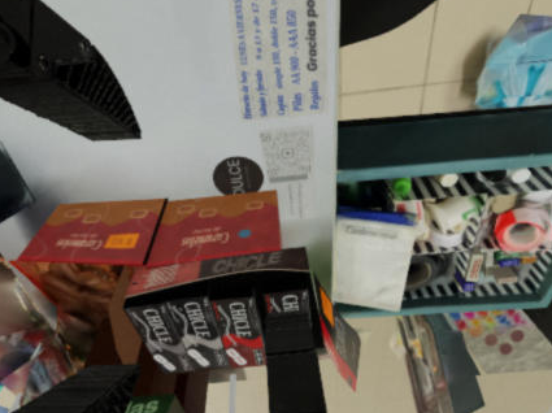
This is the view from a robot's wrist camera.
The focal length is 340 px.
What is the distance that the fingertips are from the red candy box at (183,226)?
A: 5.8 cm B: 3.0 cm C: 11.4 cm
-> C
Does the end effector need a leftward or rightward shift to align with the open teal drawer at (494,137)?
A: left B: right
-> B
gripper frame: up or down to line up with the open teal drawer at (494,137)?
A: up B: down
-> A
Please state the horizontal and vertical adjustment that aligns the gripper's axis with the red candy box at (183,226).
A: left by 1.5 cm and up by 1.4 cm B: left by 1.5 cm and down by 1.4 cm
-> A
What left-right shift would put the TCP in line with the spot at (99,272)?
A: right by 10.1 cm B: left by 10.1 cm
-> B
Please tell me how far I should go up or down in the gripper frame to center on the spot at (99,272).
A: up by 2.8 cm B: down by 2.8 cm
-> B
